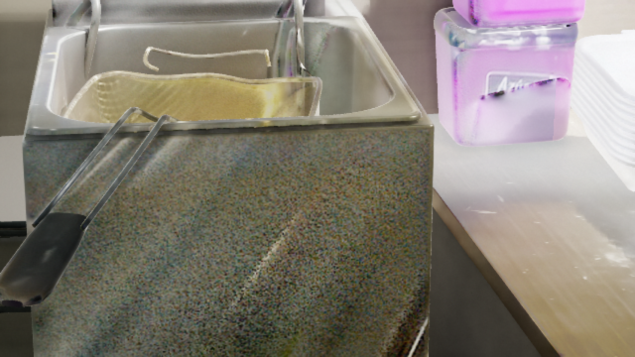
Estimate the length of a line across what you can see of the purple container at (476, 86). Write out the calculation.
Actual size: about 9.2 cm
Edge pixels: (498, 144), (505, 47)
Size in the image = sqrt((505 - 498)^2 + (144 - 47)^2) = 97 px
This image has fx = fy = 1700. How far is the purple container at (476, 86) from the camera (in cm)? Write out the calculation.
Distance = focal length * actual size / size in the image = 1700 * 9.2 / 97 = 161.2 cm
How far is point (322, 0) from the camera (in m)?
1.42
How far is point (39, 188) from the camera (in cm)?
110.3
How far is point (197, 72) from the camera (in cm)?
141.2
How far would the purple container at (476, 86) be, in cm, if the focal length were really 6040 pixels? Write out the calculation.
Distance = focal length * actual size / size in the image = 6040 * 9.2 / 97 = 572.9 cm
